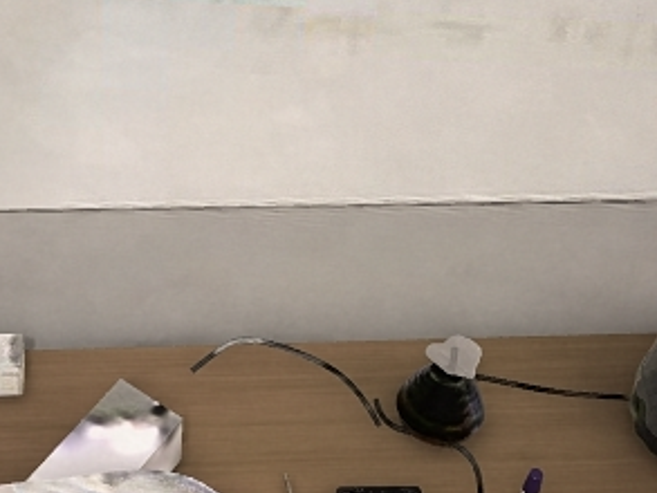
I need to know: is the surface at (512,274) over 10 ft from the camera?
Nope
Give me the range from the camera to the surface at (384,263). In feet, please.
About 5.9 ft
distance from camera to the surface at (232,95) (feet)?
About 5.3 ft
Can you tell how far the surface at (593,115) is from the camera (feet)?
About 5.5 ft
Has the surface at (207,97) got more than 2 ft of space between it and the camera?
Yep
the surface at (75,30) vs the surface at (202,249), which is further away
The surface at (202,249)
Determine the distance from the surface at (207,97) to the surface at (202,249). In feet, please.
About 0.7 ft
